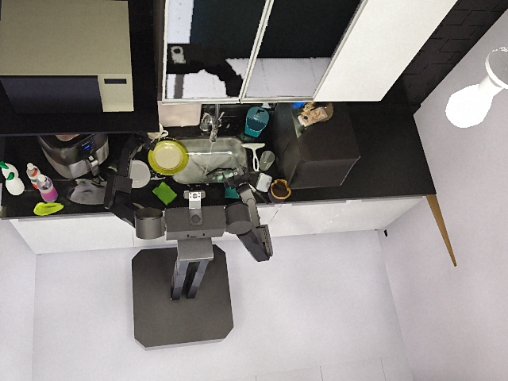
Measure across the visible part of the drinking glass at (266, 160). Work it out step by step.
Physical size ≈ 12.3 cm
Endpoints: (263, 170), (270, 150)
Apparent size = √((270 - 263)² + (170 - 150)²) = 21 px
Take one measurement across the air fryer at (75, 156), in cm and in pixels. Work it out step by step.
Physical size ≈ 30.6 cm
Endpoints: (46, 157), (107, 155)
Apparent size = √((107 - 46)² + (157 - 155)²) = 61 px
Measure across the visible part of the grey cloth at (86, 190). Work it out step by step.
Physical size ≈ 13.3 cm
Endpoints: (84, 203), (88, 179)
Apparent size = √((88 - 84)² + (203 - 179)²) = 24 px
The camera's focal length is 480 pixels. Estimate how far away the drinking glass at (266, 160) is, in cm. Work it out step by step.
Distance from the camera = focal length × physical size / apparent size = 480 × 12.3 / 21 = 281.1 cm
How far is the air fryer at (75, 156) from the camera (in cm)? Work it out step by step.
Distance from the camera = focal length × physical size / apparent size = 480 × 30.6 / 61 = 240.8 cm
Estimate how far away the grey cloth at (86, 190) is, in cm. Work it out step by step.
Distance from the camera = focal length × physical size / apparent size = 480 × 13.3 / 24 = 266.0 cm
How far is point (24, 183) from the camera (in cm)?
251.5
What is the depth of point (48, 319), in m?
3.065
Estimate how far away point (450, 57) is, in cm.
267.8
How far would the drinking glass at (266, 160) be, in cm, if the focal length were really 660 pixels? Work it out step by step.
Distance from the camera = focal length × physical size / apparent size = 660 × 12.3 / 21 = 386.6 cm
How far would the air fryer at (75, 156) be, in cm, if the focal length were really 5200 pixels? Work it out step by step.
Distance from the camera = focal length × physical size / apparent size = 5200 × 30.6 / 61 = 2608.5 cm
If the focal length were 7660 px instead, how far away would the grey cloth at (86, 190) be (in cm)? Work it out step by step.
Distance from the camera = focal length × physical size / apparent size = 7660 × 13.3 / 24 = 4244.9 cm
